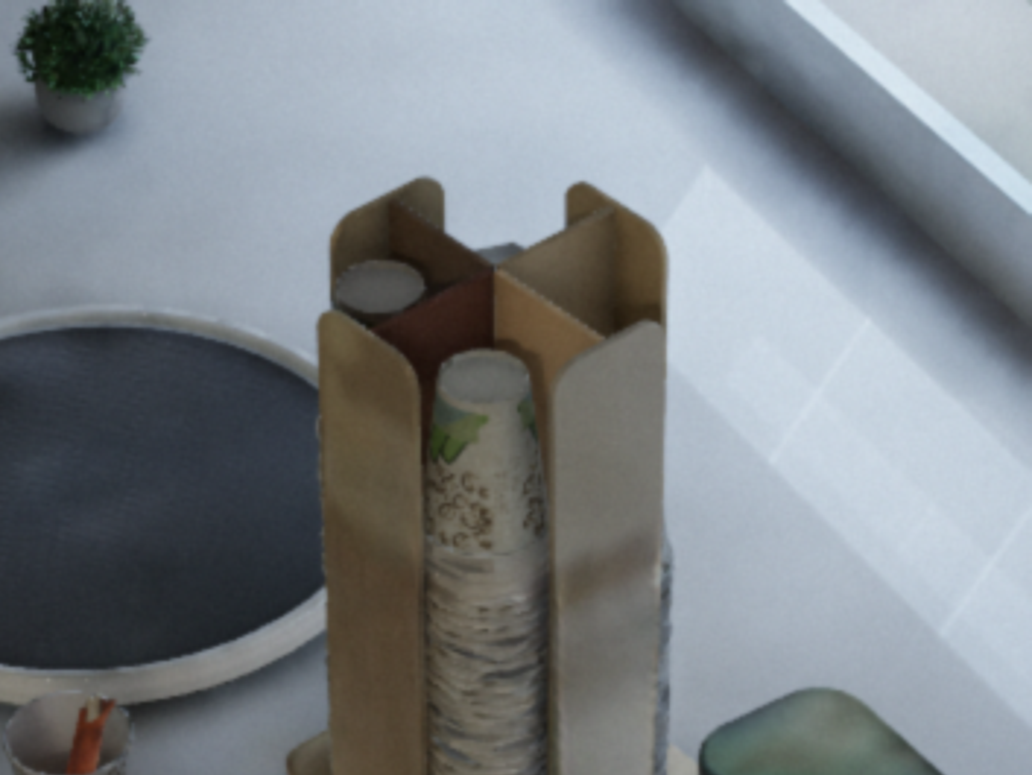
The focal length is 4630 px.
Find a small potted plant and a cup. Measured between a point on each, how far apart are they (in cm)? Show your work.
Small potted plant: pixel (68, 89), depth ~ 388.0 cm
Cup: pixel (480, 405), depth ~ 289.9 cm
Offset in the image plane ~ 40.5 cm
Depth offset = 388.0 - 289.9 = 98.1 cm
Distance = sqrt(offset in the image plane**2 + depth offset**2) = sqrt(40.5**2 + 98.1**2) = 106.1 cm
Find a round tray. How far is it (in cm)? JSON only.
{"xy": [112, 565], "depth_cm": 343.3}
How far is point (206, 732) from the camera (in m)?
3.319
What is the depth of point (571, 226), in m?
3.000
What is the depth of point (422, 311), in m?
2.935
